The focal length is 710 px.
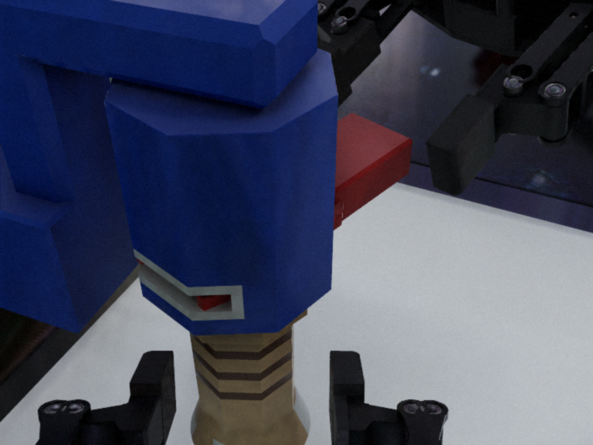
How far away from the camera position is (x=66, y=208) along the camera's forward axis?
0.535ft

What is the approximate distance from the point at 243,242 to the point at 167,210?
1.6 centimetres

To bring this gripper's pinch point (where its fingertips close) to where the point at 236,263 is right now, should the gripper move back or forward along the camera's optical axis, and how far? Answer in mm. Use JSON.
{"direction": "back", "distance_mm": 45}

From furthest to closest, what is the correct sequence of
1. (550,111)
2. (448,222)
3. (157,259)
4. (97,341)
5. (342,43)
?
1. (448,222)
2. (97,341)
3. (342,43)
4. (550,111)
5. (157,259)

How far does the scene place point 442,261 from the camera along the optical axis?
396mm

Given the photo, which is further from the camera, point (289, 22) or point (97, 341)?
point (97, 341)

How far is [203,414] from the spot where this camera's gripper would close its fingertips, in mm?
21

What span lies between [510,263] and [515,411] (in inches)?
3.16

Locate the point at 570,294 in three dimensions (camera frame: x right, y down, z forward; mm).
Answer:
(144, 38, 371)

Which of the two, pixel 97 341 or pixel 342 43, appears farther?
pixel 97 341

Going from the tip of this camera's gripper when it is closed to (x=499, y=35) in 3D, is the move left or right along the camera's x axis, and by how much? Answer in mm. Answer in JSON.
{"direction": "right", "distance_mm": 71}

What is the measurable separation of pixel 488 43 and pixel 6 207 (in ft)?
0.467

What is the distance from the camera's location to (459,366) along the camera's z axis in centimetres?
39.7

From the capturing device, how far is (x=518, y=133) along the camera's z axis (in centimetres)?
18.4

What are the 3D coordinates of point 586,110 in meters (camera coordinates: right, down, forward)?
(0.076, -0.029, 0.185)

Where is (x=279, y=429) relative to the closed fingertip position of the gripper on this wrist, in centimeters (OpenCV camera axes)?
(0.7, 1.4, 0.8)

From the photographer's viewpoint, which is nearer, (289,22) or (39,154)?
(289,22)

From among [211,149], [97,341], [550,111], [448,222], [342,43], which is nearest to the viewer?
[211,149]

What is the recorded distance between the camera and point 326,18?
0.695 ft

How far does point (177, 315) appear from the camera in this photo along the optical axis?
156mm

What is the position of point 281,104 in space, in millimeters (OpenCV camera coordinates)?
(-3, -22, 131)

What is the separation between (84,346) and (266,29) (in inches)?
8.82

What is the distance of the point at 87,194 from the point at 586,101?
13.0cm

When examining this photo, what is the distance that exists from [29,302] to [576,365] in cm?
29.7

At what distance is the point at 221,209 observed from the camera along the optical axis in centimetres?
13.3

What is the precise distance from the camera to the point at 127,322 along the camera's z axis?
33.2 centimetres

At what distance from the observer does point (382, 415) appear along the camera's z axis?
0.164 metres
